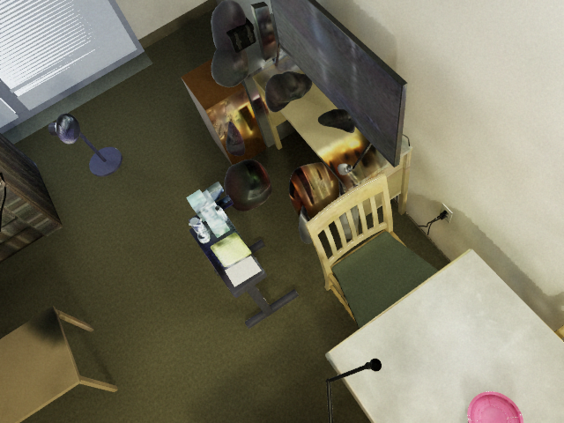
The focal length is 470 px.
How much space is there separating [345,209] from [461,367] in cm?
78.2

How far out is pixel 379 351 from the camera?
1.83 metres

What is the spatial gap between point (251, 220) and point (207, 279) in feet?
1.56

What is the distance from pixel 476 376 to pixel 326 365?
994 mm

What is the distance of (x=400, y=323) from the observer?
186.8cm

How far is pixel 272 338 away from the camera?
2695 millimetres

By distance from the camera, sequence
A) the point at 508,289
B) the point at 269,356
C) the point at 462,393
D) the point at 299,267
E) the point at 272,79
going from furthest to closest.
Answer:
1. the point at 299,267
2. the point at 269,356
3. the point at 272,79
4. the point at 508,289
5. the point at 462,393

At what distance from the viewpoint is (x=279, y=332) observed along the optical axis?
8.873ft

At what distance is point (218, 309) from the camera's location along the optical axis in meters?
2.84

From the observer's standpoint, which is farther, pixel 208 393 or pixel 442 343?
pixel 208 393

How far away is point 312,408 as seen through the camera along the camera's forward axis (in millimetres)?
2486

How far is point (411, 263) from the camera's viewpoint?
227.2cm

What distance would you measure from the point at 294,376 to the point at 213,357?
48.7 cm

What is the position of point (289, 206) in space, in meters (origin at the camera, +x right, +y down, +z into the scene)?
(0.049, -0.032, 3.076)

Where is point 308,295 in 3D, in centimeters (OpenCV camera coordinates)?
(15.9, 49.8, 277.5)

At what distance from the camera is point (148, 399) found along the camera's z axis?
8.741 feet

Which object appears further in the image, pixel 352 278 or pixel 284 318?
pixel 284 318

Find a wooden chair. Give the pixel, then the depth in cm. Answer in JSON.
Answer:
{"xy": [371, 281], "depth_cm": 226.8}
